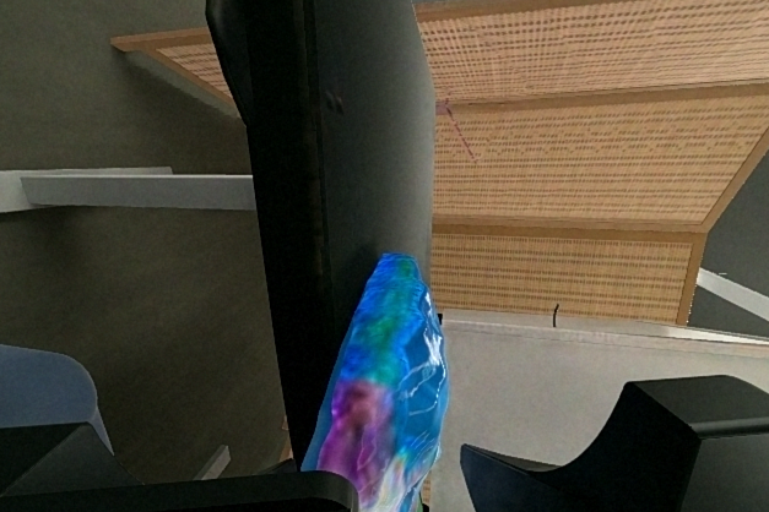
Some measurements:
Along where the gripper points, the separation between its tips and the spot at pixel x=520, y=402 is 28.1 cm.
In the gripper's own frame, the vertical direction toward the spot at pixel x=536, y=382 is down.
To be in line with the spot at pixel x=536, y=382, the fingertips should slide 25.8 cm right.
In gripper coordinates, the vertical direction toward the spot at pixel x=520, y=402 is down.
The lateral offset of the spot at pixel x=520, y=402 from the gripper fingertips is 23.2 cm right.
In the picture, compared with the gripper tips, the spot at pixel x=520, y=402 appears higher.
